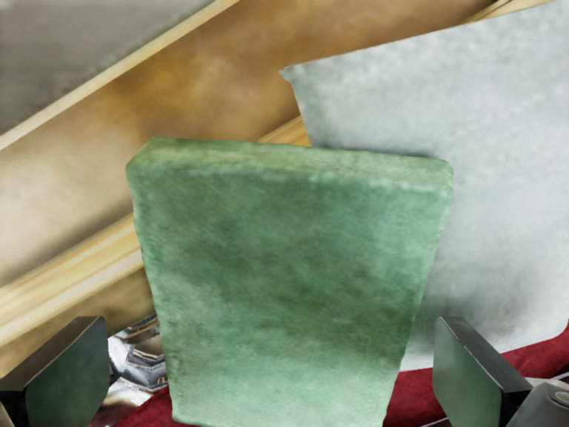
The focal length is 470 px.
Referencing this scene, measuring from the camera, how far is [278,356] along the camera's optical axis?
0.128m

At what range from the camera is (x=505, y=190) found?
4.18 inches

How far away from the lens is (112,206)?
7.40 inches

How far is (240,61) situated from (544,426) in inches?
5.72

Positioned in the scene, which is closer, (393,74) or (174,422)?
(393,74)

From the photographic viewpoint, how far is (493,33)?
0.095 m

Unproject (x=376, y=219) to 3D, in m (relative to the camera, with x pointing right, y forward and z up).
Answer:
(0.019, 0.094, -0.001)

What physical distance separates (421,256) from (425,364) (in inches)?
2.31

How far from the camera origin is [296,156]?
3.75 inches

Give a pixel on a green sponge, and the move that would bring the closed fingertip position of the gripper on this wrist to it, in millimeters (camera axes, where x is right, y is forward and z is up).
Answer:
(284, 327), offset (4, -15, 4)

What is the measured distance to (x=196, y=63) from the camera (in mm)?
170

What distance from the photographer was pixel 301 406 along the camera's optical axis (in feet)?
0.465

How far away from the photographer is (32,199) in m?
0.184

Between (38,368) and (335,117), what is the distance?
3.10 inches

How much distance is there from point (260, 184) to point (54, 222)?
0.426 feet

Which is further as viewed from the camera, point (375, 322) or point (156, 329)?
point (156, 329)

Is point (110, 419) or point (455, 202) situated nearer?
point (455, 202)

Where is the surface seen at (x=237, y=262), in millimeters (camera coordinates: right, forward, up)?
(-11, 107, -11)
